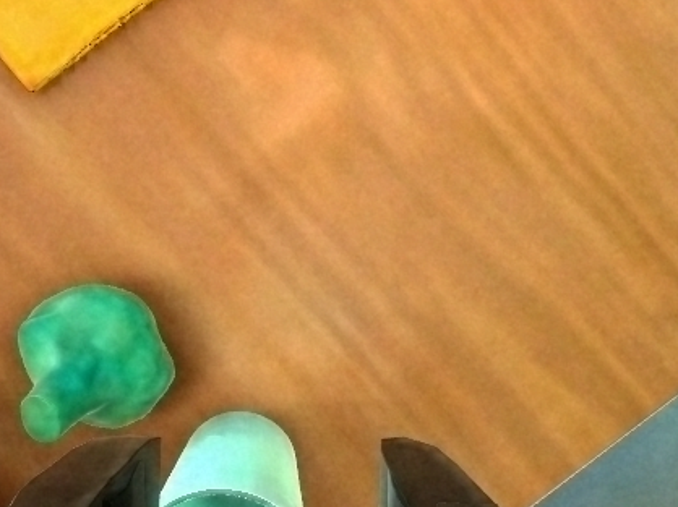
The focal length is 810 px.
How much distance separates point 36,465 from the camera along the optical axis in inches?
11.20

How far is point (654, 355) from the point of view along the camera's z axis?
0.937 feet

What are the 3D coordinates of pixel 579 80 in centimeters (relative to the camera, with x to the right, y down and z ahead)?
(7.7, -5.6, 26.7)

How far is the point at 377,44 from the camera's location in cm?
26.2

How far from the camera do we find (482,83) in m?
0.265

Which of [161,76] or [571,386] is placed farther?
[571,386]

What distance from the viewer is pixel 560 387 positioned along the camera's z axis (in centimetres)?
28.7

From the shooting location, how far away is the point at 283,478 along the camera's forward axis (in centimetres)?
24.0

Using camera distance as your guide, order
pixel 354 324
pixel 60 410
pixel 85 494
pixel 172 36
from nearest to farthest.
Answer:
pixel 85 494, pixel 60 410, pixel 172 36, pixel 354 324

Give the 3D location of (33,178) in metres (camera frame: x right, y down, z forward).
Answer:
(-0.102, -0.025, 0.265)

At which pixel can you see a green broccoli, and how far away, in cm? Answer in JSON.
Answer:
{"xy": [85, 329], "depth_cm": 24.4}

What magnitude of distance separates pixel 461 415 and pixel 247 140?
0.397ft

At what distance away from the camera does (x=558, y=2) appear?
0.858 ft

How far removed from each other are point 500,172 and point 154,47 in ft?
0.391

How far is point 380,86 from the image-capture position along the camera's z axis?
0.264 metres

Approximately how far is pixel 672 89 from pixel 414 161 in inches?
3.35

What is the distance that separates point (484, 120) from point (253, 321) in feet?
0.333

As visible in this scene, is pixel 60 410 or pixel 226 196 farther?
pixel 226 196
